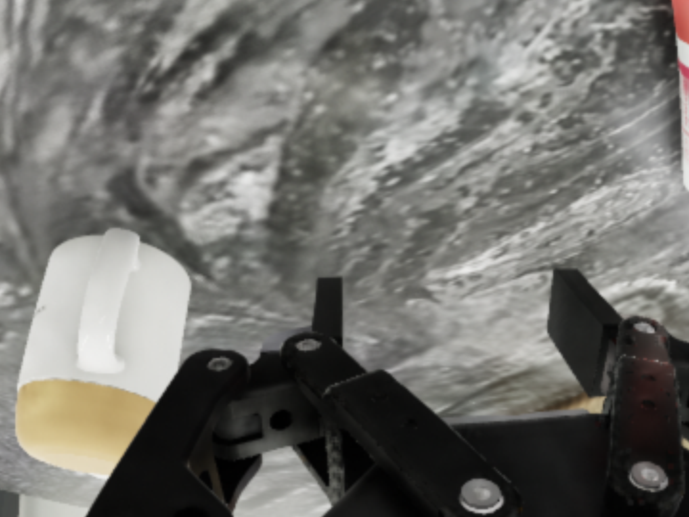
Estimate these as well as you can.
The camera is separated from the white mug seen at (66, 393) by 25.0 cm.
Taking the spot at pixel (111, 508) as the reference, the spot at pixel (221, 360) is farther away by 3.9 cm.
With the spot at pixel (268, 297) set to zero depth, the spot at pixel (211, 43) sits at -15.8 cm.
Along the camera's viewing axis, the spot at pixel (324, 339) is 12.2 cm out.
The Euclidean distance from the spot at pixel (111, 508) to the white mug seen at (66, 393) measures 20.1 cm.
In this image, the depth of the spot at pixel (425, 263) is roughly 32.5 cm.
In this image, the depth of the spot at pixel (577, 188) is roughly 26.7 cm.
